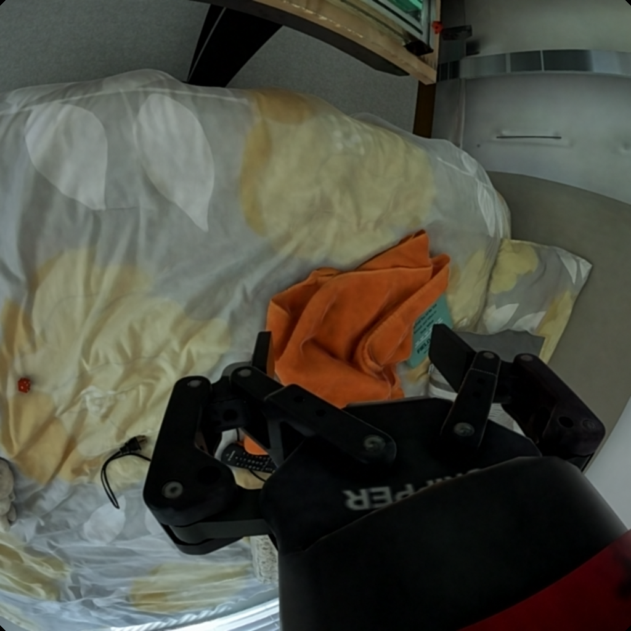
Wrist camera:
Comparing the black cord at (132, 445) and pixel (569, 98), the smaller distance from the camera belongs to the black cord at (132, 445).
By my estimate, pixel (518, 162) is one hundred five centimetres from the camera.
The distance between the lens and pixel (405, 297) is fifty-six centimetres.
In this image, the depth of pixel (271, 484) is roughly seven centimetres.
